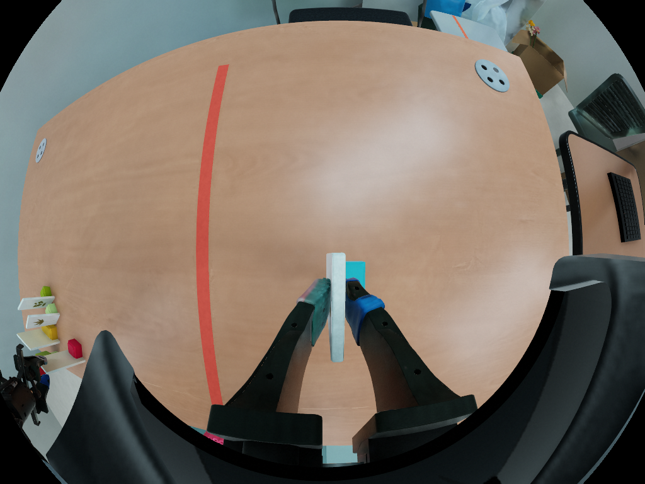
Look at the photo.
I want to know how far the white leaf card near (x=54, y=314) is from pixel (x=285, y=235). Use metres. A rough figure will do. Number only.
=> 0.59
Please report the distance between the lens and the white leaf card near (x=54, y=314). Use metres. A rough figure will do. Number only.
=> 0.29
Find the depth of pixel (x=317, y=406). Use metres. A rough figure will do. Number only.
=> 0.29
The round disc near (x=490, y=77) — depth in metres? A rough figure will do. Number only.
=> 0.30
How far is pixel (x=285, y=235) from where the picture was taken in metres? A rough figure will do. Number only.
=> 0.30
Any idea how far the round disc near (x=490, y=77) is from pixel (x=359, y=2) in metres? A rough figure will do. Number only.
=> 1.42
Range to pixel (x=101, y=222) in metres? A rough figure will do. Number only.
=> 0.31
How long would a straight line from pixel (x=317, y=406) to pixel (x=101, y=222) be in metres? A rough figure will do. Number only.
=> 0.47
